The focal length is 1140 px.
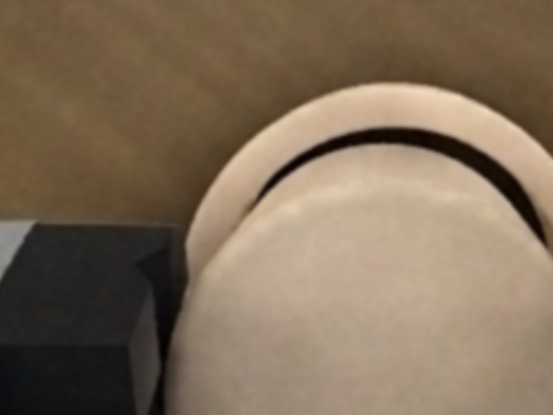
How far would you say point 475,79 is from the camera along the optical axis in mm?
115

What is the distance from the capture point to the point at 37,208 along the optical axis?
0.400 feet

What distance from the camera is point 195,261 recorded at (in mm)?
106

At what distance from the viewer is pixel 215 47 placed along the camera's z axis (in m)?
0.118

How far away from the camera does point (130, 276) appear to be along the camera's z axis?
0.238 ft

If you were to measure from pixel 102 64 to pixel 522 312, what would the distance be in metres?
0.061

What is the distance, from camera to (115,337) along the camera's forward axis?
0.067 metres

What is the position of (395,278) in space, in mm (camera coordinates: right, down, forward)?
(8, 5, 74)

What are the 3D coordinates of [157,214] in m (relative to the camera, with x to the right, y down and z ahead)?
(-0.012, 0.001, 0.121)

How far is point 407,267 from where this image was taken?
0.074m

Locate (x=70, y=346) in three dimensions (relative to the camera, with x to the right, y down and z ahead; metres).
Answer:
(-0.011, 0.008, 0.066)

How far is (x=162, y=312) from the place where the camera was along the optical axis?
77 mm

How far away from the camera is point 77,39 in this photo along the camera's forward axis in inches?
4.69
